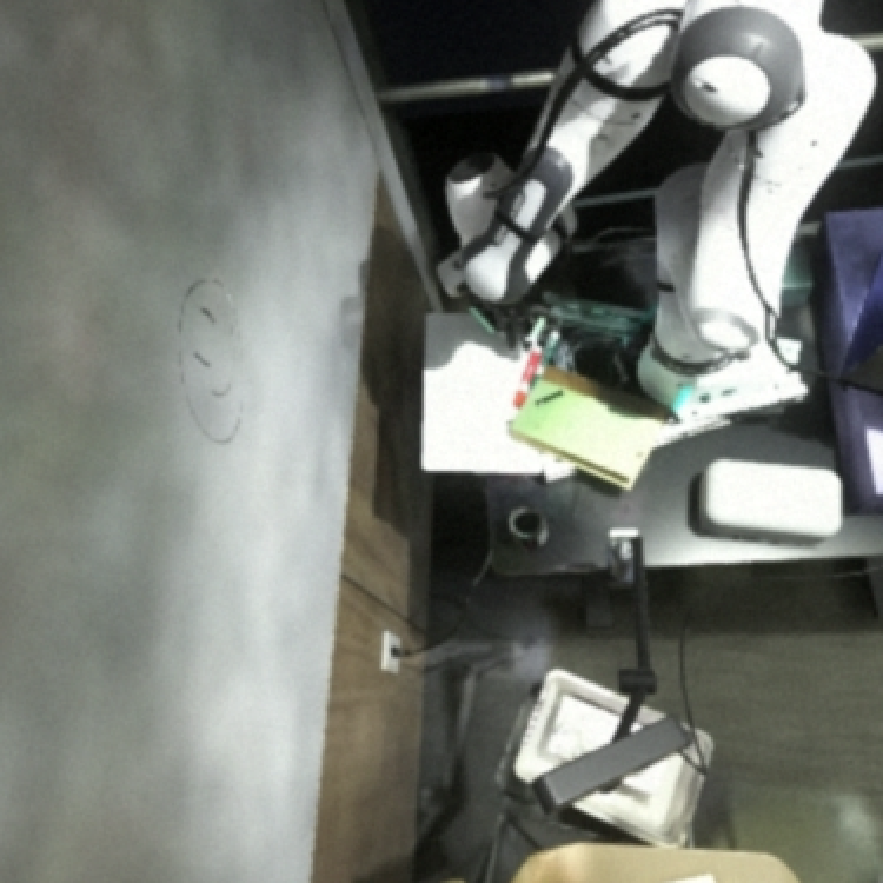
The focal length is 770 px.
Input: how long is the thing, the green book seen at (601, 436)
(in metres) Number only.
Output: 0.22
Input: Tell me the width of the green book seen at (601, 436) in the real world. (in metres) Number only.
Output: 0.15
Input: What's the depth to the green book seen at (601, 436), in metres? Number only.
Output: 1.23
